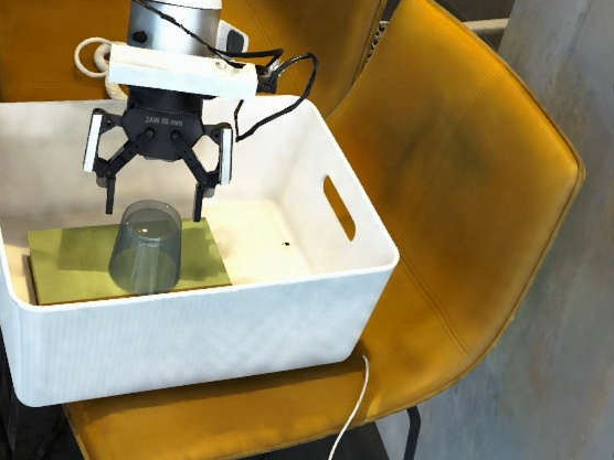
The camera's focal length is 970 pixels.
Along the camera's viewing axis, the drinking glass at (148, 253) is 977 mm out.
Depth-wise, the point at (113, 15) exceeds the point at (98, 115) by 559 mm.
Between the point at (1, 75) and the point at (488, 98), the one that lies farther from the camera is the point at (1, 75).
